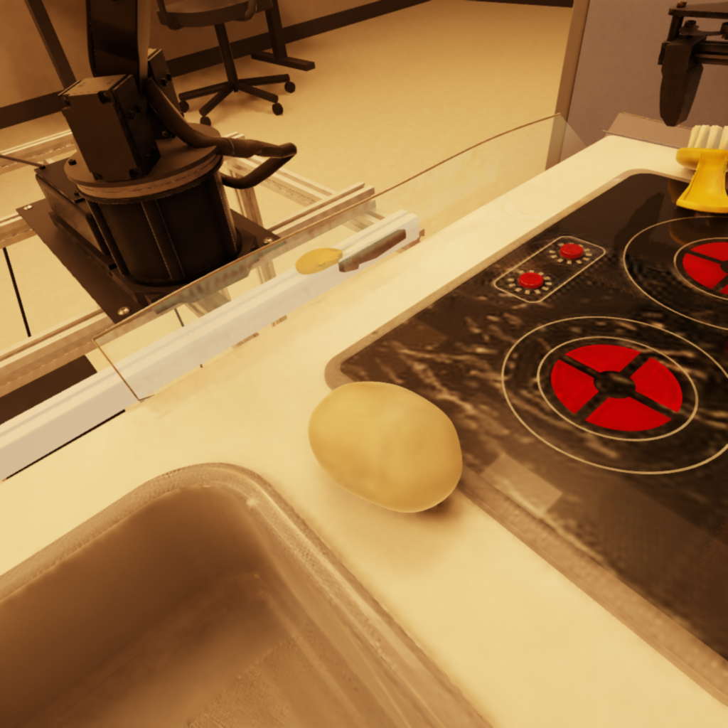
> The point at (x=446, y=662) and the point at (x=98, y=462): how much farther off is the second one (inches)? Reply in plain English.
Depth difference is 2.7 in.
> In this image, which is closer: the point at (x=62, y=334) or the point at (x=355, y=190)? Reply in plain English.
The point at (x=62, y=334) is closer to the camera.
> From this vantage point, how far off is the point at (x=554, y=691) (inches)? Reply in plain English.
Looks like 5.7 in.
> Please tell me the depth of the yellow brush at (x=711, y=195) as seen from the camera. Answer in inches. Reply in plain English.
About 12.4 in.
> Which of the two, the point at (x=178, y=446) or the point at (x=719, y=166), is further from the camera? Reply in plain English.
The point at (x=719, y=166) is farther.
